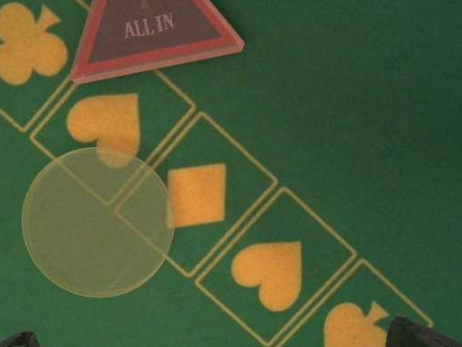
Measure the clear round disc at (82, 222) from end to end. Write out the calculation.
Real size: about 6.0 cm
Opposite edges: (21, 222), (174, 222)
Size in pixels = 174 - 21 = 153 px
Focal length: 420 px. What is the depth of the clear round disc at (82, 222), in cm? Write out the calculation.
Depth = focal length * real size / size in pixels = 420 * 6.0 / 153 = 16.5 cm
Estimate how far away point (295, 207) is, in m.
0.173
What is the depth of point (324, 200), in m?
0.173
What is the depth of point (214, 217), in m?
0.174
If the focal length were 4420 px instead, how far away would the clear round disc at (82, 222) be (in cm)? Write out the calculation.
Depth = focal length * real size / size in pixels = 4420 * 6.0 / 153 = 173.3 cm
